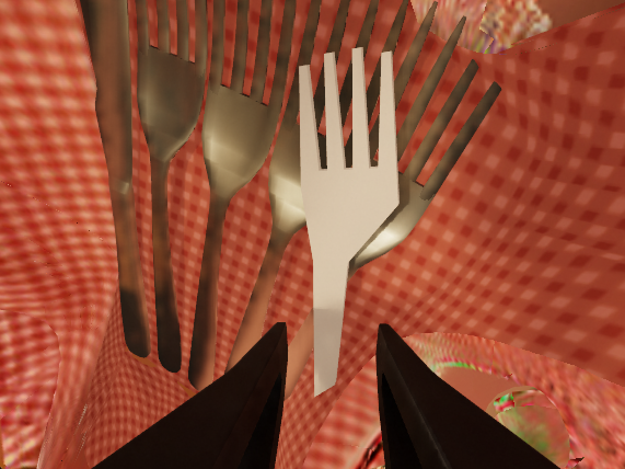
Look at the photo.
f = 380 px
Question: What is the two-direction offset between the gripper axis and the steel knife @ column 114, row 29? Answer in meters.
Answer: Move 0.064 m to the left and 0.084 m up.

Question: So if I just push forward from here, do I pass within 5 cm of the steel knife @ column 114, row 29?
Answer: No

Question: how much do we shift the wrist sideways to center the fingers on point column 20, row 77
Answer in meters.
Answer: Close to 0.099 m to the left.

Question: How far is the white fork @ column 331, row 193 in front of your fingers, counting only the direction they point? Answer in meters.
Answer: 0.007 m in the pointing direction.

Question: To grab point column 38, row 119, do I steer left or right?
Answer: Pretty sure it's left.

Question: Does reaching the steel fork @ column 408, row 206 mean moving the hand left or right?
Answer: Pretty sure it's right.

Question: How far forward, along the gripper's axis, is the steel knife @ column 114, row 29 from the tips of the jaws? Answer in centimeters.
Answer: About 4.0 cm along the axis.

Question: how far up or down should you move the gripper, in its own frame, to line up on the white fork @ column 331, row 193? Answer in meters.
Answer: The up/down offset of the white fork @ column 331, row 193 from the tool axis, in gripper coordinates, is 0.045 m up.

